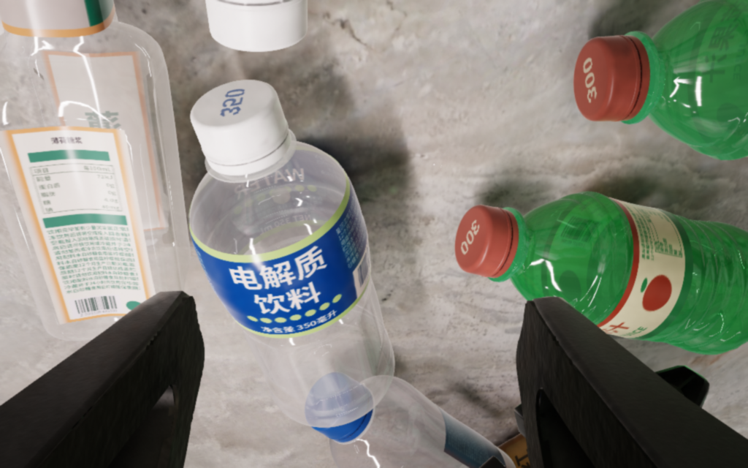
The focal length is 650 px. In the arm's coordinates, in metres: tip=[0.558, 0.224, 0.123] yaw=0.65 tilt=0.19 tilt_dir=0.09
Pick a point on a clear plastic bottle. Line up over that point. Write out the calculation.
Clear plastic bottle: at (295, 286)
Spot straight below the gripper: (298, 6)
Error right in the picture ≈ -0.011 m
Error up in the picture ≈ -0.090 m
Picture right, in the arm's axes = (cos(yaw), sin(yaw)) = (cos(0.65), sin(0.65)) = (0.796, 0.605)
Picture up, in the arm's axes = (-sin(yaw), cos(yaw)) = (-0.605, 0.796)
Move = error right · picture right + error up · picture up = -0.011 · (0.796, 0.605) + (-0.090) · (-0.605, 0.796) = (0.046, -0.078) m
Target = tip + move = (0.558, 0.224) + (0.046, -0.078) = (0.604, 0.146) m
Length of the move = √(0.046² + (-0.078)²) = 0.091 m
Lined up before moving (within 0.02 m)? 0.091 ≥ 0.02, so no
